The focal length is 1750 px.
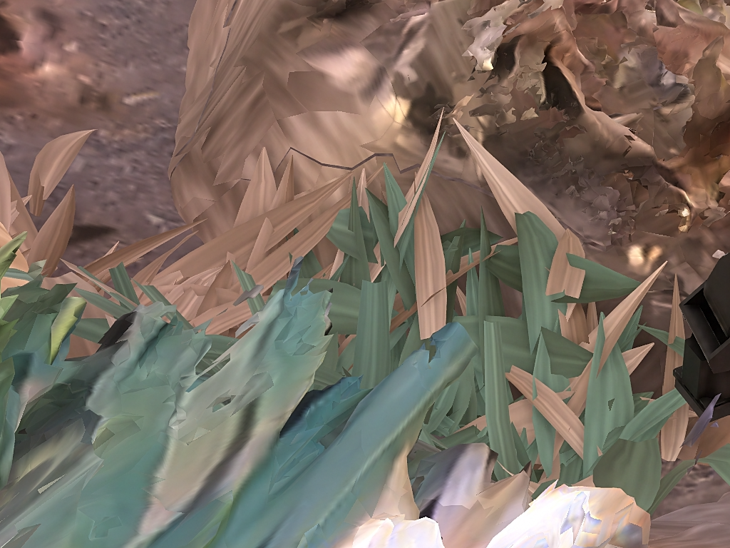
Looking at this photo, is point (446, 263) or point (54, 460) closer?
point (54, 460)

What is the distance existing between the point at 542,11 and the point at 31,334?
32.65 inches

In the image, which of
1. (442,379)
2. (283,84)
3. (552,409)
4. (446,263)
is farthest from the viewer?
(283,84)

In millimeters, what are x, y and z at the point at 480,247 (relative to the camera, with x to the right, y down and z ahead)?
(133, -31, 2016)

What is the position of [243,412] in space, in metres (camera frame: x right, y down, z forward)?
(-0.093, 0.106, 1.333)

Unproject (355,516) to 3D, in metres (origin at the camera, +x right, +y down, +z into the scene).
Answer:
(-0.007, 0.178, 1.287)

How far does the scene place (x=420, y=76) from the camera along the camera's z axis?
2.117 metres

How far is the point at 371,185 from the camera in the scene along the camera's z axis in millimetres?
2066

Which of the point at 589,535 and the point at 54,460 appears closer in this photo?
the point at 589,535

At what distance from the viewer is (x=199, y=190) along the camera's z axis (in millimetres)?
2240

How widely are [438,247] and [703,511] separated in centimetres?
42.1

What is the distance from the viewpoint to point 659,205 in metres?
2.024

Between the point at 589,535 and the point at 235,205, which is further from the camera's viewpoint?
the point at 235,205

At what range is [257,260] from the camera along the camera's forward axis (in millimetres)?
2096

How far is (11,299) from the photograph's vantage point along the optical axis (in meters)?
1.305

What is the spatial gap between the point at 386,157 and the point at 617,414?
1.405ft

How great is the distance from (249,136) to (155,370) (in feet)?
2.713

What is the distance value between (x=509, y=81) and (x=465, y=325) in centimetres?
29.6

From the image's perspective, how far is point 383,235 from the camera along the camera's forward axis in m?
1.993

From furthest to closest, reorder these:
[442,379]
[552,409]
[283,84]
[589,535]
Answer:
1. [283,84]
2. [552,409]
3. [442,379]
4. [589,535]

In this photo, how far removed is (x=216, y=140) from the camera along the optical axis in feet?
7.347

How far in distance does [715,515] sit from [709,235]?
38.0 cm

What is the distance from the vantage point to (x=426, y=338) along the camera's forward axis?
1966mm
